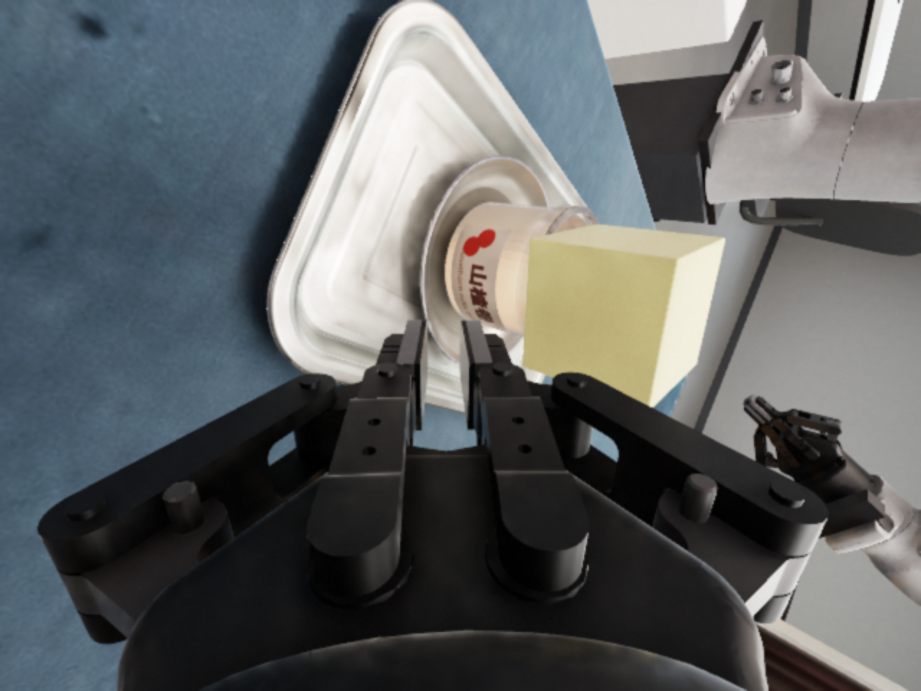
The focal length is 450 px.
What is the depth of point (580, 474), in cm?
11.0
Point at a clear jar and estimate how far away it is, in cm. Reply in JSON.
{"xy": [472, 261], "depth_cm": 25.6}
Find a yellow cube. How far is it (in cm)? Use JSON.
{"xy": [618, 297], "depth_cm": 19.7}
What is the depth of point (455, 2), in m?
0.236
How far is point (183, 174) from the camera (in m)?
0.167
